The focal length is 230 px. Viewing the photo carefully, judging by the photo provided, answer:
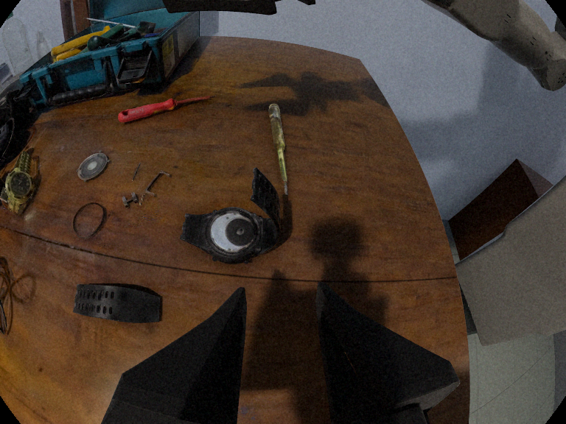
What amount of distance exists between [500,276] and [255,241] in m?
0.349

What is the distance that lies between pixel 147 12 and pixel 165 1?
1.601 ft

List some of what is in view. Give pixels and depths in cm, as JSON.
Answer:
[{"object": "gold wristwatch", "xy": [21, 185], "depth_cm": 14.7}, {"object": "black wristwatch", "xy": [194, 235], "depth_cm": 17.4}, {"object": "red screwdriver", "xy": [133, 115], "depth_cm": 24.0}, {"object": "grey oval disc", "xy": [90, 163], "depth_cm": 20.5}, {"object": "yellow screwdriver", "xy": [275, 127], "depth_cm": 26.1}]

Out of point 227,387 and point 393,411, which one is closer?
point 393,411

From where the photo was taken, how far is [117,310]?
0.129m

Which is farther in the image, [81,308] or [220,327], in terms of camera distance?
[81,308]

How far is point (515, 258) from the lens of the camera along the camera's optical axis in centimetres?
20.0

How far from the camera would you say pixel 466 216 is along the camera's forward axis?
120.8 cm

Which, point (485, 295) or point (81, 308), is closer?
point (81, 308)

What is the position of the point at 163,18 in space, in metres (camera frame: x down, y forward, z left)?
(-0.474, 0.376, 0.294)

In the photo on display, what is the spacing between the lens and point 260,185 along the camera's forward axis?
5.34 inches

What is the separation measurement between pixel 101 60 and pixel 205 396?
0.410m

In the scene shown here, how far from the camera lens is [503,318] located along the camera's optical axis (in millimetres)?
210

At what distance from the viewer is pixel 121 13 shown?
1.099 feet

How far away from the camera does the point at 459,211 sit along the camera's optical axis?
4.203 ft

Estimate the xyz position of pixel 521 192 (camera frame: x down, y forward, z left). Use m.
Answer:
(-0.106, 0.781, -1.292)

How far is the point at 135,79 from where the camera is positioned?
239 millimetres

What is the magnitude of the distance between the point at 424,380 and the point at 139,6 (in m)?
0.742
